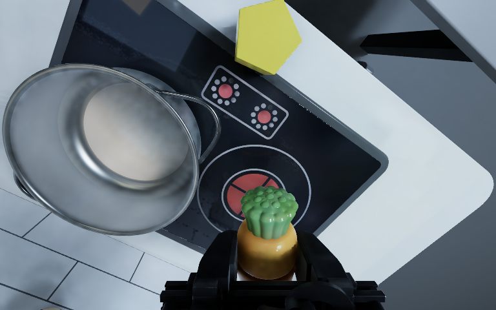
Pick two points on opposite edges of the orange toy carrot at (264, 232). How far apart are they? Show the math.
Real span ≈ 3.3 cm
Endpoints: (237, 232), (296, 234)
Span in pixels = √((296 - 237)² + (234 - 232)²) = 59 px
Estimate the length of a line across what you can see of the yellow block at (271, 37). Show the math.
Real span ≈ 3.8 cm
Endpoints: (236, 35), (301, 39)
Span in pixels = √((301 - 236)² + (39 - 35)²) = 65 px
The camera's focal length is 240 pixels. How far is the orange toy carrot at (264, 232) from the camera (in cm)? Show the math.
Depth = focal length · real span / span in pixels = 240 · 3.3 / 59 = 13.4 cm
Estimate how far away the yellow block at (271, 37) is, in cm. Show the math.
Depth = focal length · real span / span in pixels = 240 · 3.8 / 65 = 14.0 cm
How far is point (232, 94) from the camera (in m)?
0.190
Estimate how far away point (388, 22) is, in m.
0.662
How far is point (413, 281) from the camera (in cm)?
108.5
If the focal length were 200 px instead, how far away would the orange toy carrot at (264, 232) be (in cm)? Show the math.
Depth = focal length · real span / span in pixels = 200 · 3.3 / 59 = 11.2 cm
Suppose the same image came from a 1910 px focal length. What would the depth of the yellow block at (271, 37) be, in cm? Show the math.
Depth = focal length · real span / span in pixels = 1910 · 3.8 / 65 = 111.7 cm
